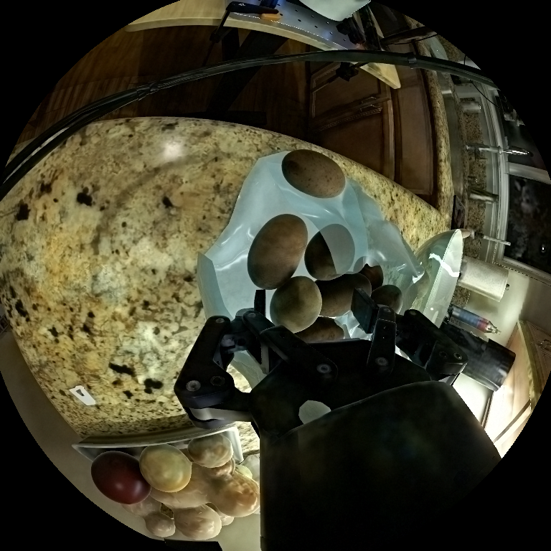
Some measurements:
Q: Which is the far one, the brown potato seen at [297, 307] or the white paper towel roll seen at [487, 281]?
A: the white paper towel roll
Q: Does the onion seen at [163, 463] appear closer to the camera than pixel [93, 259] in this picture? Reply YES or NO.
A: NO
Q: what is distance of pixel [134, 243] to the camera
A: Depth: 13.7 cm.
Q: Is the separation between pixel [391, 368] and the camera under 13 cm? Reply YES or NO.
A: YES
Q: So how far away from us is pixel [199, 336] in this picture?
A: 9.3 cm, roughly.
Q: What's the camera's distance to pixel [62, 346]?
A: 11.2 cm, roughly.
